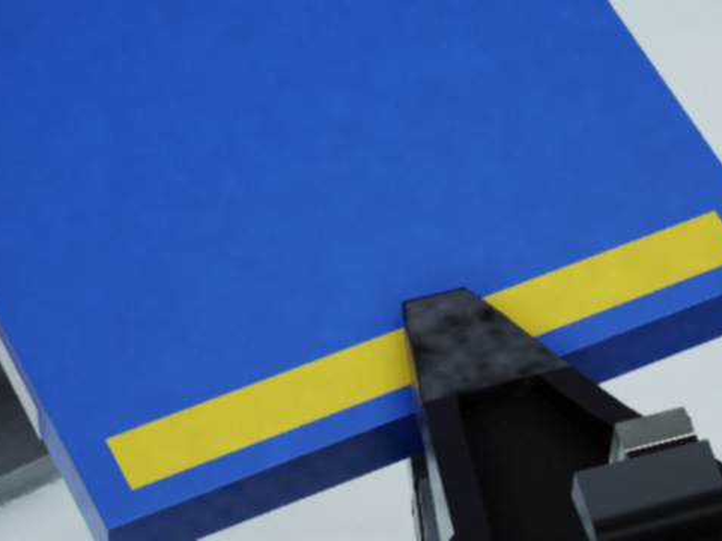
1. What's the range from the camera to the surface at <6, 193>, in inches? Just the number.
20.9
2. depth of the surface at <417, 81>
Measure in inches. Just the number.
21.5
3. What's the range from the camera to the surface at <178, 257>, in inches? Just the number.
20.6
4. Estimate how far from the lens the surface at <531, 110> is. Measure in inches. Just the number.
21.4
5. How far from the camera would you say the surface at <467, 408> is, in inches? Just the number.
19.7
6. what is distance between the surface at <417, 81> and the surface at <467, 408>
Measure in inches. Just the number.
2.7
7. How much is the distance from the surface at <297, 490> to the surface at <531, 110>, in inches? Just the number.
3.1
